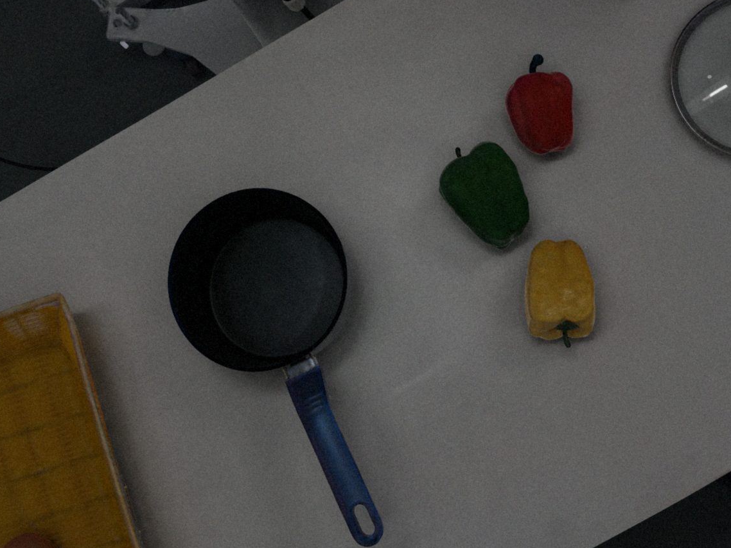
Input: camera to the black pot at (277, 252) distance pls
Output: 915 mm.
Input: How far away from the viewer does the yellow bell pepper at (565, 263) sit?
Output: 825 mm.
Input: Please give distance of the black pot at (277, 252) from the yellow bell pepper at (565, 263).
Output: 289 mm.
